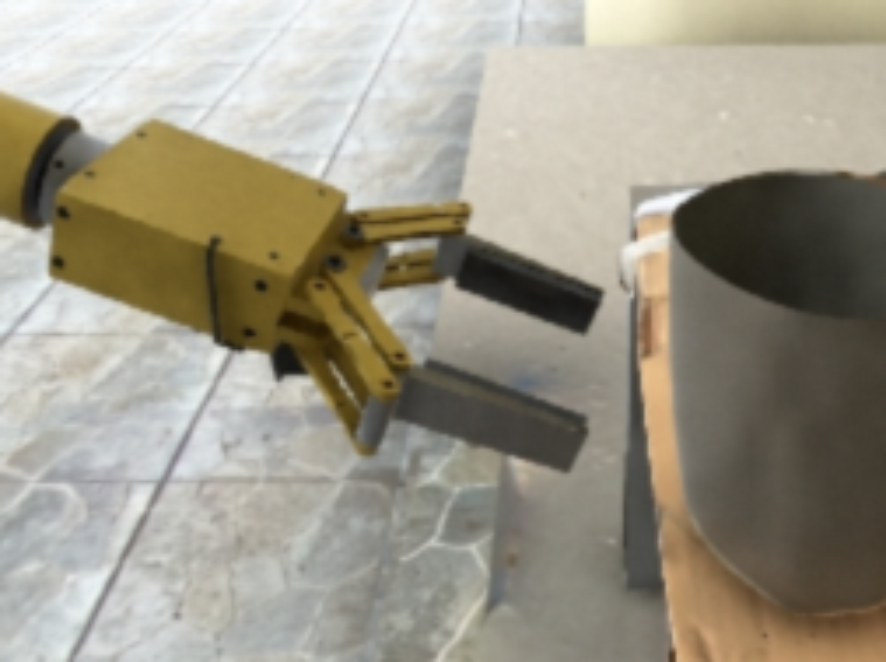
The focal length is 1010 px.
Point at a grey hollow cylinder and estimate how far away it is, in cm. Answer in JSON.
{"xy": [803, 394], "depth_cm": 35.9}
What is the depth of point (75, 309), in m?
1.80
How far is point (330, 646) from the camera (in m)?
1.11
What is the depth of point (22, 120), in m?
0.40
